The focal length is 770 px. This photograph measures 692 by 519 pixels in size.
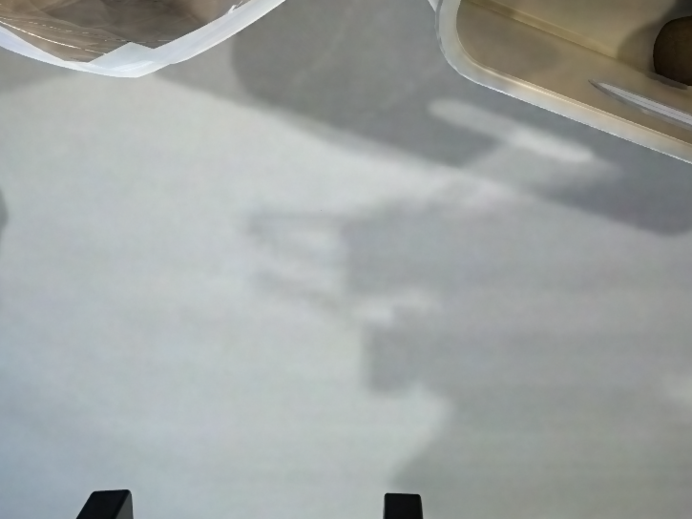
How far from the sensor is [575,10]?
0.440 m

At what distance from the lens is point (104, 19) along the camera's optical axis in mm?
347

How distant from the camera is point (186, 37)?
0.094m

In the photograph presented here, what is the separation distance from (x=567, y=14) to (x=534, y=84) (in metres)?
0.173

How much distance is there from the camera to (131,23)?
34.8cm

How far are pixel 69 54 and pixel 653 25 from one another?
1.216 feet

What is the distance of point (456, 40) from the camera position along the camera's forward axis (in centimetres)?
28.3

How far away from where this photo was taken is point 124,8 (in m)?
0.366

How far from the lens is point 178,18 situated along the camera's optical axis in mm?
351

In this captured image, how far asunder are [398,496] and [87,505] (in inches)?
2.23

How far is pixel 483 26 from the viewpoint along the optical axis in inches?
14.59

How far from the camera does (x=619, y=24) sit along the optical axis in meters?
0.445

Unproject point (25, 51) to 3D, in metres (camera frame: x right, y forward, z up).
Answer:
(-0.059, 0.138, 0.039)

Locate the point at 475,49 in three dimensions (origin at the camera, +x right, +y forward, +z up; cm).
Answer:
(5.3, 31.0, 8.6)

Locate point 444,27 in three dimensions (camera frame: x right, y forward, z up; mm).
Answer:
(36, 280, 86)
